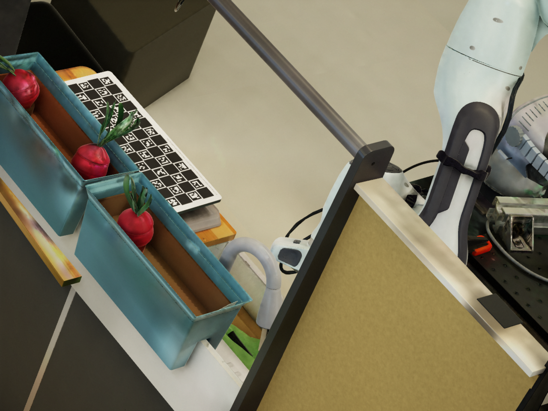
Does the camera see the grey faucet at (253, 247) at a greater distance than the surface at (266, 226)? (Y/N) N
I need the actual distance from the grey cable at (538, 276) to the red radish at (93, 162), not the on-screen one. (in m) Leave out the unit. 0.66
In the actual world, the surface at (334, 298) is how far from the grey faucet at (253, 247), in m? Leave out the unit. 0.20
From the camera, how far is the red radish at (93, 162), in m? Leave out the unit. 3.01
what depth is the grey cable at (538, 276) at
(in m) Leave out the unit. 3.17
What is the distance between the camera and the surface at (54, 396), in m? Leave out the unit. 3.19
Would the surface at (497, 49) be more than 2 meters from the camera in this shot? (Y/N) Y
